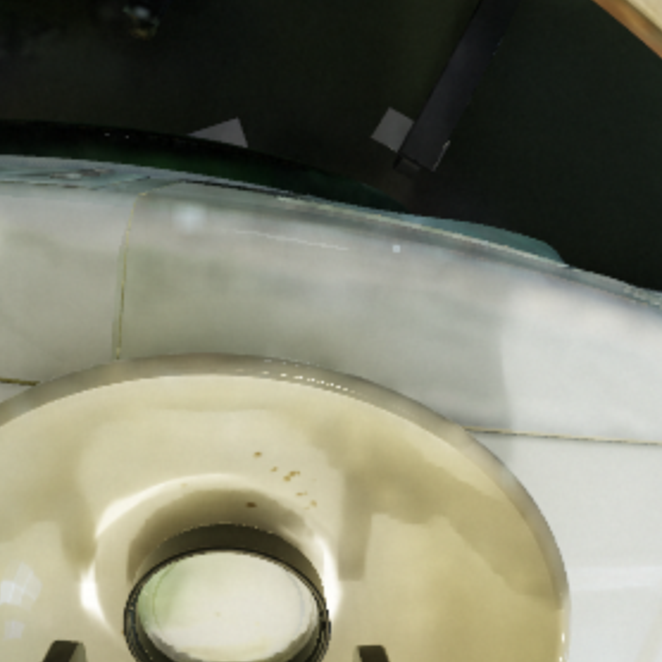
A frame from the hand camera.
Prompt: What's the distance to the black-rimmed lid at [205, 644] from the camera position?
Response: Roughly 0.139 m

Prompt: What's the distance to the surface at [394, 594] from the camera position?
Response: Roughly 0.143 m

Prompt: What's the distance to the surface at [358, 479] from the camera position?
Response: Roughly 0.134 m

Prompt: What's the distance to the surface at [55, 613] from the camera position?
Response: Roughly 0.132 m

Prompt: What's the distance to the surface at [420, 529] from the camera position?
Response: Roughly 0.135 m

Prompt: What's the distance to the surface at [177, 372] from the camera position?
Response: Roughly 0.086 m

